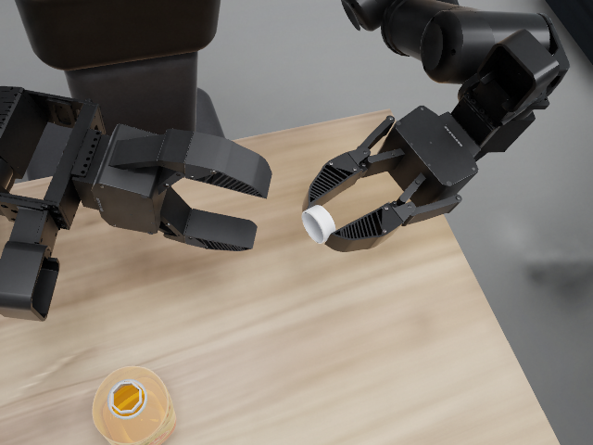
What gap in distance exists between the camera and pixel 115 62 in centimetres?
69.6

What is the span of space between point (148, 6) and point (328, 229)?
14.08 inches

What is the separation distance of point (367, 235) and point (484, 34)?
264 millimetres

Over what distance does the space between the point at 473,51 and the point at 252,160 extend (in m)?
0.298

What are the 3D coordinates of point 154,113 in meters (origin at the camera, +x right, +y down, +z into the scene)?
(-0.213, -0.163, 0.822)

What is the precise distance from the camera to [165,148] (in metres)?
0.385

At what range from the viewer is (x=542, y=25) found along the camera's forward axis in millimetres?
578

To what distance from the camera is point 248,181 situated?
392 millimetres

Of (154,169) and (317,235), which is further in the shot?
(317,235)

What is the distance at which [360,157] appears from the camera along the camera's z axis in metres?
0.487

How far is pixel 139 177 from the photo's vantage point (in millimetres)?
407

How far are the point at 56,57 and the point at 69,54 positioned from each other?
0.053 feet

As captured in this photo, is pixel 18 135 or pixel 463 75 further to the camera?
pixel 463 75

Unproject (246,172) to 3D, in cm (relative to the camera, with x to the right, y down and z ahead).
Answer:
(-3.6, -3.5, 39.3)

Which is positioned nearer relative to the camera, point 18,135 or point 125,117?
point 18,135

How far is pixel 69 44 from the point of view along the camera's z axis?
2.079 feet

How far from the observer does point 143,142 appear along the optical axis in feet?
1.315
